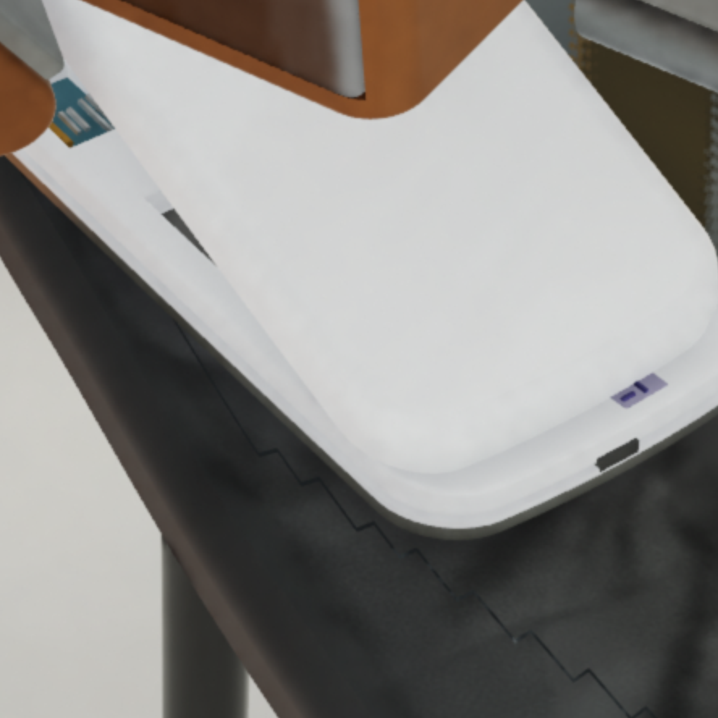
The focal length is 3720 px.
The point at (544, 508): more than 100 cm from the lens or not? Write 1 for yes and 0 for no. 0
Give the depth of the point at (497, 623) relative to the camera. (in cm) approx. 49.3 cm
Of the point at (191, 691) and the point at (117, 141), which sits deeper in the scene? the point at (191, 691)
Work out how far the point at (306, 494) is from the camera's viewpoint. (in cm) approx. 51.0 cm
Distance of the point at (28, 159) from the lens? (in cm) approx. 55.3 cm
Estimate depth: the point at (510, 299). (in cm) approx. 50.8 cm
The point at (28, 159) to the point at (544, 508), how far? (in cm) approx. 10.1 cm
